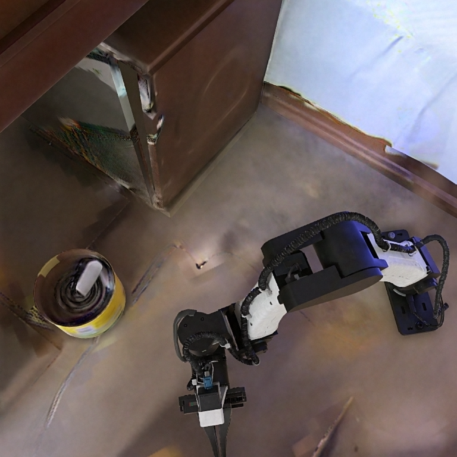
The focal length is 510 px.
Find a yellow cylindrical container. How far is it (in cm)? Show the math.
Position in the image: (82, 279)
Endpoints: (48, 261), (112, 326)
Apparent size = √((112 - 48)² + (326 - 261)²) = 91 px
True size ≈ 16.2 cm
Depth = focal length · true size / apparent size = 510 · 16.2 / 91 = 90.8 cm
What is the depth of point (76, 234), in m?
1.01
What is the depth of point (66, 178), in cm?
106.0
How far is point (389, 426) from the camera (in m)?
0.86
